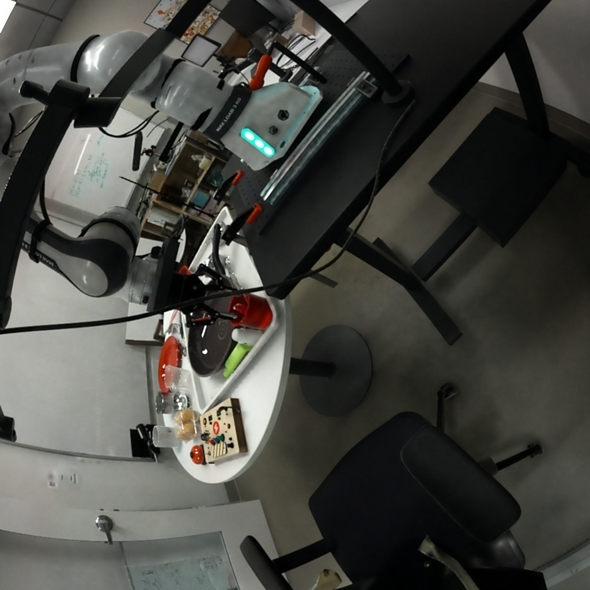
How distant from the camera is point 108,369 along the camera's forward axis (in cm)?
176.8

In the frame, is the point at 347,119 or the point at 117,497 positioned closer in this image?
the point at 347,119

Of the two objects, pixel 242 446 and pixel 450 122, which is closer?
pixel 242 446

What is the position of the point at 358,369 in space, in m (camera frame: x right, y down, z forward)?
(0.297, 0.349, 1.307)

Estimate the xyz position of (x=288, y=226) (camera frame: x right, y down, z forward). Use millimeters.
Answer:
(-10, -119, 489)

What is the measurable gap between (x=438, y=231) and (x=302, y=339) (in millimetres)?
947

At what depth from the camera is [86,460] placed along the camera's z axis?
3.940 ft

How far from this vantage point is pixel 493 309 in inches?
36.33

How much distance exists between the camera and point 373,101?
0.411 m

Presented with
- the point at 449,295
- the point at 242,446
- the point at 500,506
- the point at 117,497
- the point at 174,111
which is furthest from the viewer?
the point at 117,497

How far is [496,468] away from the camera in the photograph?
0.470 m

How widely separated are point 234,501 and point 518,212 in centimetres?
220.7

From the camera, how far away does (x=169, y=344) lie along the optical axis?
120.1 centimetres

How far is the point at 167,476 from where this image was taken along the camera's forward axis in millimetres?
1488

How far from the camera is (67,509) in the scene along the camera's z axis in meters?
0.787

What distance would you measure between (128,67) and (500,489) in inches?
27.40

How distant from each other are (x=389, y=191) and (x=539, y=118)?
0.892m
